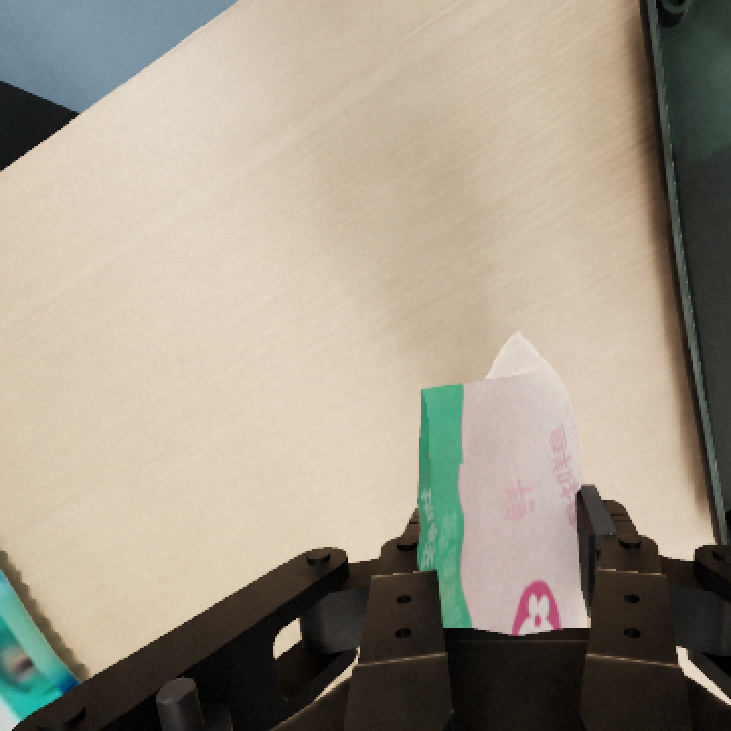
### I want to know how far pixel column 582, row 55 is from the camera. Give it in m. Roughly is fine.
The depth is 0.24 m.

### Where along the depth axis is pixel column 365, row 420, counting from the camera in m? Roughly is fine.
About 0.29 m.

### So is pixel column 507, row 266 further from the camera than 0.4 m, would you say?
no

